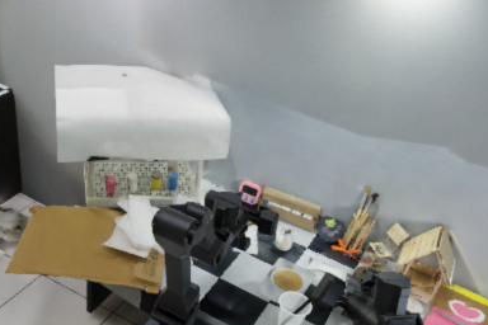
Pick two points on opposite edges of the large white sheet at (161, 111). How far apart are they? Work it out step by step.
Actual size ~ 44.5 cm
Opposite edges: (55, 113), (225, 111)
Apparent size = sqrt((225 - 55)**2 + (113 - 111)**2) = 170 px
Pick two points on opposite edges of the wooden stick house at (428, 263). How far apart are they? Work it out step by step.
Actual size ~ 14.6 cm
Opposite edges: (416, 236), (439, 286)
Apparent size = sqrt((439 - 416)**2 + (286 - 236)**2) = 55 px
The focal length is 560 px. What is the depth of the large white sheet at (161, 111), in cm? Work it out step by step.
Depth = focal length * actual size / apparent size = 560 * 44.5 / 170 = 146.6 cm
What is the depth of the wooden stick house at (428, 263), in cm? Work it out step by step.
Depth = focal length * actual size / apparent size = 560 * 14.6 / 55 = 148.7 cm
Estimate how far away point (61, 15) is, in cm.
172.6
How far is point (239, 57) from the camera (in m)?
1.495
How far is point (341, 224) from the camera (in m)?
1.593
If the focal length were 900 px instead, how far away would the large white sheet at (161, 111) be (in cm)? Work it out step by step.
Depth = focal length * actual size / apparent size = 900 * 44.5 / 170 = 235.6 cm
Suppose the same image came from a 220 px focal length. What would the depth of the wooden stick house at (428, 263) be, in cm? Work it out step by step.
Depth = focal length * actual size / apparent size = 220 * 14.6 / 55 = 58.4 cm
